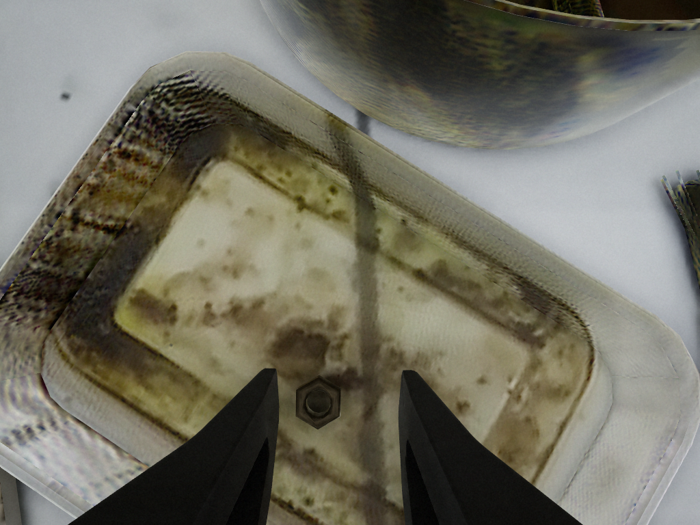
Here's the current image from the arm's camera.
The dark metal nut @ (317,383): more than 10 inches from the lens or not? Yes or no?
=> no
How much distance separates the camera from point (236,245)?
=> From the viewpoint of this photo, point (236,245) is 6.1 inches away.
I need the actual distance from the dark metal nut @ (317,383) to point (236,245), not the on-screen one.
=> The segment joining the dark metal nut @ (317,383) and point (236,245) has a length of 1.9 inches.
